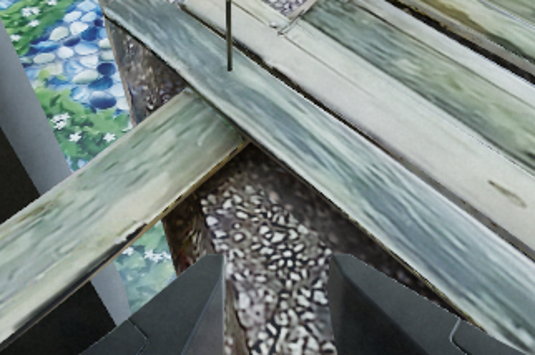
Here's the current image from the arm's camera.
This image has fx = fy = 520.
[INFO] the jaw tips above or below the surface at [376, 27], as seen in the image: below
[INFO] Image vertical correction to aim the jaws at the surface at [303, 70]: up
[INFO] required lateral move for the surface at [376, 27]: right
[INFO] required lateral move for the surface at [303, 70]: right
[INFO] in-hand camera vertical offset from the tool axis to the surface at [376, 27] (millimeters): up: 45
